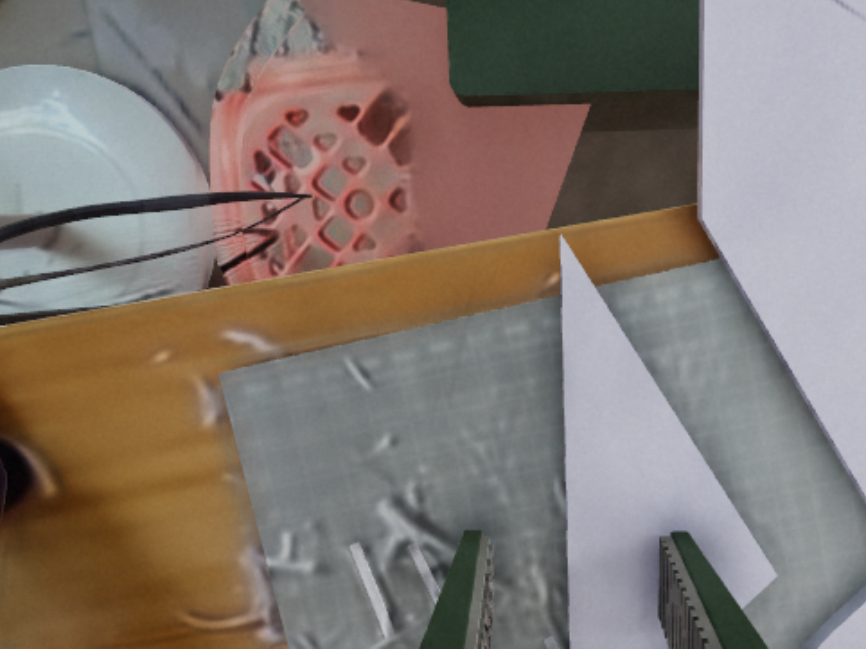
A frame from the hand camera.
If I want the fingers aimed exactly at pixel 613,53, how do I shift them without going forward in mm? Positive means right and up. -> 50, 215
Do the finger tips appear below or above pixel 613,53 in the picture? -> below
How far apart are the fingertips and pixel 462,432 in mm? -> 47
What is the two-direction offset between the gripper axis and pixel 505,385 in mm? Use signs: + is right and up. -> -18, 49
